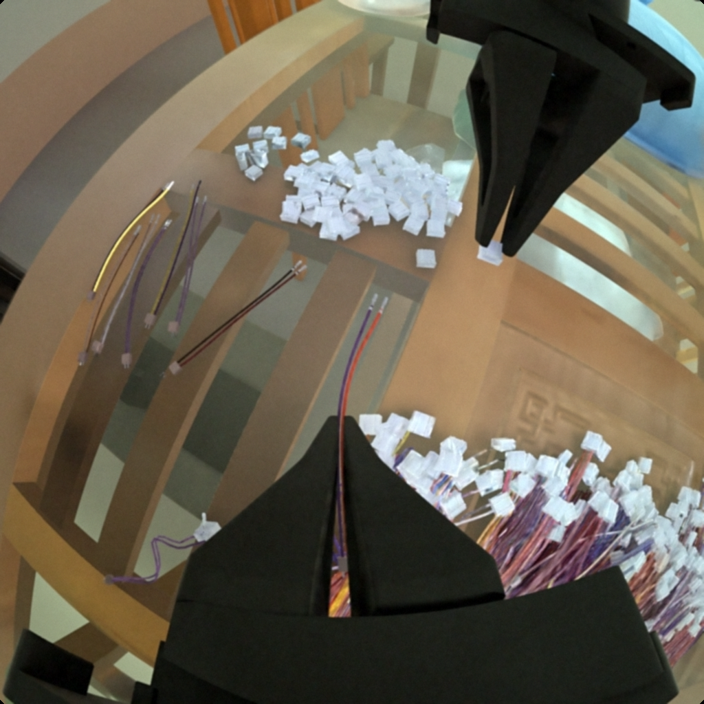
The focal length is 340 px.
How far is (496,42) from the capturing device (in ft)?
0.208

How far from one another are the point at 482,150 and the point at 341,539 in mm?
158

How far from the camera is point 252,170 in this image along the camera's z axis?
19.2cm

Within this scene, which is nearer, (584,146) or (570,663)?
(570,663)

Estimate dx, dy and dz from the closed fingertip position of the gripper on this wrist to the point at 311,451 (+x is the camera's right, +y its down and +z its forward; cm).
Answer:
(-0.6, -0.2, -3.4)

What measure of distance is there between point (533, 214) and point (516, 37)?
6.2 centimetres

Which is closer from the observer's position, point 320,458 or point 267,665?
point 267,665

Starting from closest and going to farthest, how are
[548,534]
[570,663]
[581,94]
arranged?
[570,663] → [581,94] → [548,534]

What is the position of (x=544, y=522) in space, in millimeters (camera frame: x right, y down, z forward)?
(91, 81, 129)

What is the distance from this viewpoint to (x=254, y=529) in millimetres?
49

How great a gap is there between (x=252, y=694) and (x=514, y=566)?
0.501ft

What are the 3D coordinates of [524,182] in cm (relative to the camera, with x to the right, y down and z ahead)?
(7.1, -7.0, 11.6)

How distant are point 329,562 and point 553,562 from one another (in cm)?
11.5

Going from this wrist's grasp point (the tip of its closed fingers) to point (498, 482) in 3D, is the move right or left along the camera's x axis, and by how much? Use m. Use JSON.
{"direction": "right", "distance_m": 0.072}

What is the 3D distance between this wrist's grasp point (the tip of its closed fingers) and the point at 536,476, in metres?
0.104

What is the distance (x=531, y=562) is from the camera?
0.452 feet

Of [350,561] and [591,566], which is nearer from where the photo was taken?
[350,561]

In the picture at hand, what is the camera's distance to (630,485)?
0.127 m

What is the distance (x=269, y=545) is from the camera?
0.045m

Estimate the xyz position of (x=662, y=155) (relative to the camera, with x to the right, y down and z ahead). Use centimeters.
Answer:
(36.5, -23.1, 23.2)

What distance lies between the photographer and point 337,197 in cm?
18.6

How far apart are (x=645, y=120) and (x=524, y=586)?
0.456m

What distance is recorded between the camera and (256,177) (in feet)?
0.639

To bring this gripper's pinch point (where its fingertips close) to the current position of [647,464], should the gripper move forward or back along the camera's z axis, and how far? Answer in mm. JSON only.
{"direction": "forward", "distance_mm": 32}

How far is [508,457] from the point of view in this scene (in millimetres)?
145

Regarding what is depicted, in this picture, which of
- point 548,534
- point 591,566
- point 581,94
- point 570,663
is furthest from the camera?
point 548,534

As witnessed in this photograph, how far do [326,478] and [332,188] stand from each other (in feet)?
0.566
